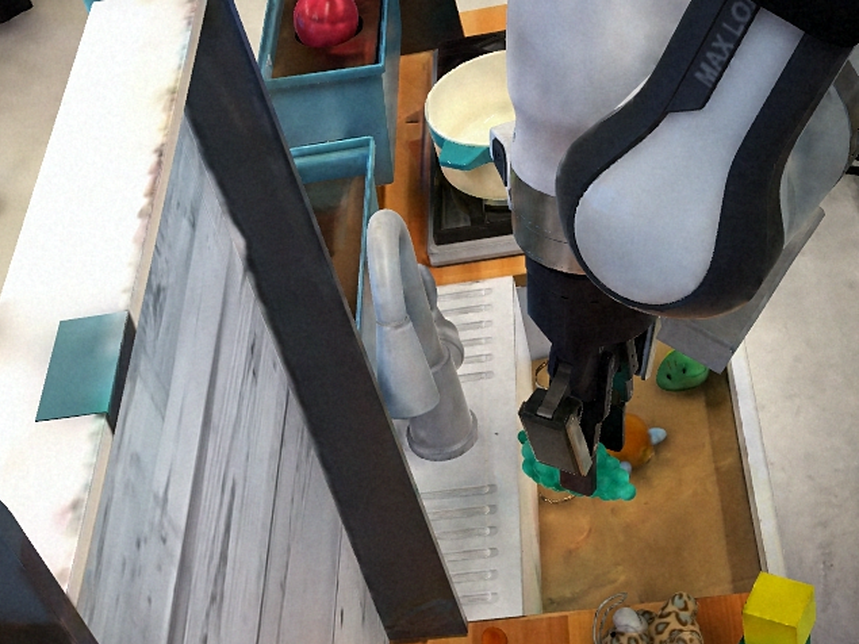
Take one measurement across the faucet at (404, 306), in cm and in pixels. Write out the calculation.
Actual span ≈ 12.4 cm
Edge pixels: (397, 212), (414, 417)
Apparent span = √((414 − 397)² + (417 − 212)²) = 206 px
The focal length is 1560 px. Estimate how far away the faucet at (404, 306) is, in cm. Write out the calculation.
Depth = focal length × actual span / apparent span = 1560 × 12.4 / 206 = 93.9 cm
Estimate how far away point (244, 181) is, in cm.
72.6
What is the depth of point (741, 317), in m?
0.770
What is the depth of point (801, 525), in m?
1.668
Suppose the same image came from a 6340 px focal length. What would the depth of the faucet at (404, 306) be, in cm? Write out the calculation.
Depth = focal length × actual span / apparent span = 6340 × 12.4 / 206 = 381.6 cm
